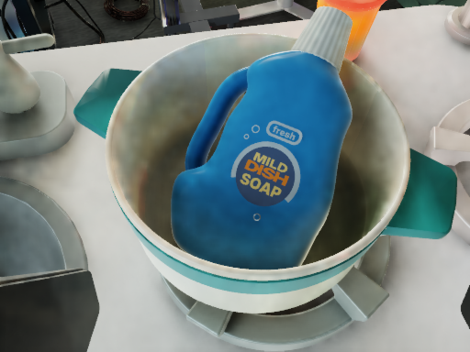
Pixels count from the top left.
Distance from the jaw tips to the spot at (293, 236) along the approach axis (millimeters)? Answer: 73 millimeters
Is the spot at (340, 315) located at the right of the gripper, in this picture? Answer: yes
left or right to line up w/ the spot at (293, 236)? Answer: right
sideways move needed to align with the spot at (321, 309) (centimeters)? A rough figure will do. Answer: right: 3 centimeters
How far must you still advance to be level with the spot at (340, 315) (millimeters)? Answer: 80 millimeters
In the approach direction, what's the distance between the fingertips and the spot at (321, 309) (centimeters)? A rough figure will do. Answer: 8 centimeters
